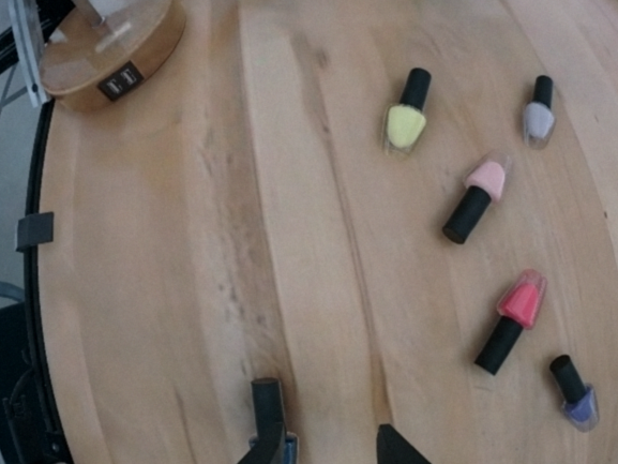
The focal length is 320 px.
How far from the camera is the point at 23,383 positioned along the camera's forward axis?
152 mm

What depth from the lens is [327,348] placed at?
0.164 metres

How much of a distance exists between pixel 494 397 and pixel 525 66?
23.8 cm

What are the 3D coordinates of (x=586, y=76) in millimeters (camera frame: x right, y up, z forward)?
(245, 137, 189)

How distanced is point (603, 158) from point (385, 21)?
0.202 m

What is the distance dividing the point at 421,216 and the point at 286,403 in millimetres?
127

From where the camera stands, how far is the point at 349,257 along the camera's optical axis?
17.3 centimetres

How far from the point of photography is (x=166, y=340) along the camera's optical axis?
0.169m

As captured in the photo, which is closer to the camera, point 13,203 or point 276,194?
point 276,194

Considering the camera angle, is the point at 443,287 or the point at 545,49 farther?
the point at 545,49

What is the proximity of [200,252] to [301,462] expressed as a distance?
13.4 centimetres

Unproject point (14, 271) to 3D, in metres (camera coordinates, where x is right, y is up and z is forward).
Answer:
(-1.389, -0.193, 1.079)

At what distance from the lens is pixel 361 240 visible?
0.571 feet

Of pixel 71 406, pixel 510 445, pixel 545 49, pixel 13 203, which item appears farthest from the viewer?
pixel 13 203

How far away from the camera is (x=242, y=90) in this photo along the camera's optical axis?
0.650 ft

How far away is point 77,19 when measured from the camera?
192 mm

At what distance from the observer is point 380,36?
0.662ft
